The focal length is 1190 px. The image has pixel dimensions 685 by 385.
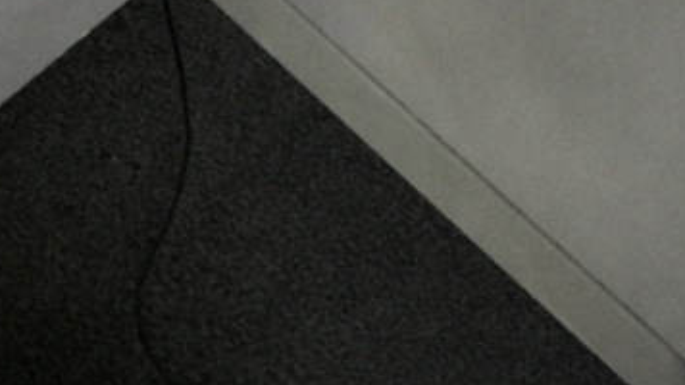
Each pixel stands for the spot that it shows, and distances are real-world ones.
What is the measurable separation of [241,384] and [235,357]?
0.094 ft

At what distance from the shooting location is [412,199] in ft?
4.274

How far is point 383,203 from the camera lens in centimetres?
129.7

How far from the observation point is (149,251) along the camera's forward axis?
1241mm

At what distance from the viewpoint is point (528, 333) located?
4.156 ft

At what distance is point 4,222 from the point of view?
1.230 meters

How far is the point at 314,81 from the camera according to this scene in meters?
1.300

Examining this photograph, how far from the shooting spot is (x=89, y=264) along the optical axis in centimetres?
122.6

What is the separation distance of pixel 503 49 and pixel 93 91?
1.628 ft

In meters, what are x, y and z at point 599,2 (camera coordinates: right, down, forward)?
(0.182, -0.136, 0.883)

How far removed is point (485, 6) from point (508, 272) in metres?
0.374

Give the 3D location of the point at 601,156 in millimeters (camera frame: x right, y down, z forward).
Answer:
(213, -29, 1020)

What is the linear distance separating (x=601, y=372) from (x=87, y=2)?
0.644m

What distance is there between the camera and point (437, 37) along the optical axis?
1075 mm

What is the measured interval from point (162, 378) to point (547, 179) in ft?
1.401

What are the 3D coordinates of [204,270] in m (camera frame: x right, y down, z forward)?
(-0.145, 0.082, 1.242)

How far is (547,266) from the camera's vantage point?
121.5 centimetres
